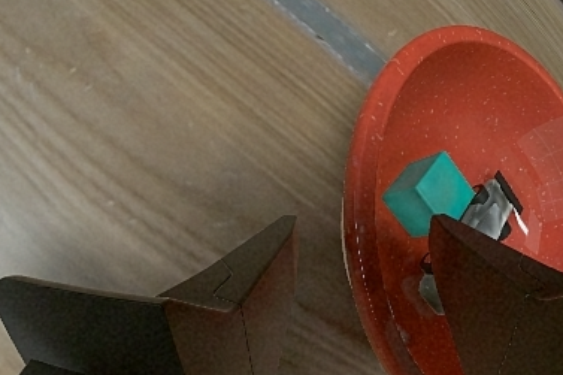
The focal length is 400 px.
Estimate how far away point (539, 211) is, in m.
0.20
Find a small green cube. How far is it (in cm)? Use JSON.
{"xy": [426, 181], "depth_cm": 15.2}
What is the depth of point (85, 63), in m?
0.13
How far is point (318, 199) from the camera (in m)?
0.16
